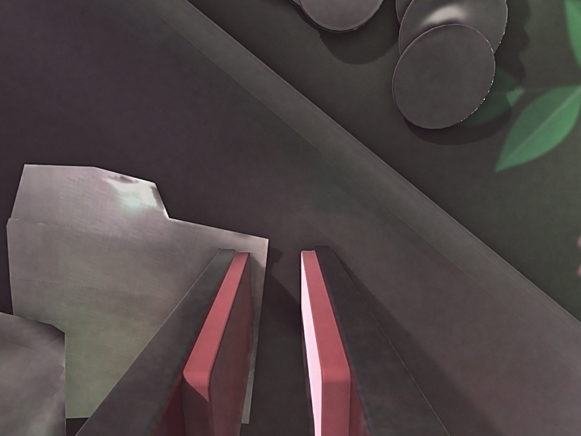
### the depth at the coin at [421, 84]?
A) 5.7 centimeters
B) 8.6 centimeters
B)

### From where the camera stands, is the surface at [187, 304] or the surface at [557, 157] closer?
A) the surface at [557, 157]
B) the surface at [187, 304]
B)

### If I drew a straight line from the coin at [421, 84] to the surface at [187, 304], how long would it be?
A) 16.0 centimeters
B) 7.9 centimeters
B)

